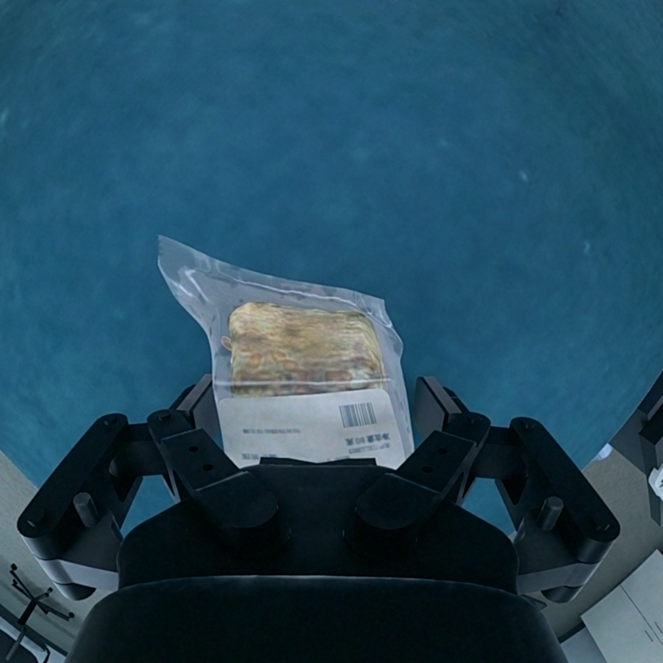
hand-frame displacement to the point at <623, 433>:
325mm right, then 108mm down, then 75mm forward
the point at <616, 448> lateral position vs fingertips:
364mm right
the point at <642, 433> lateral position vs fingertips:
274mm right
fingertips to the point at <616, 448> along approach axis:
103mm
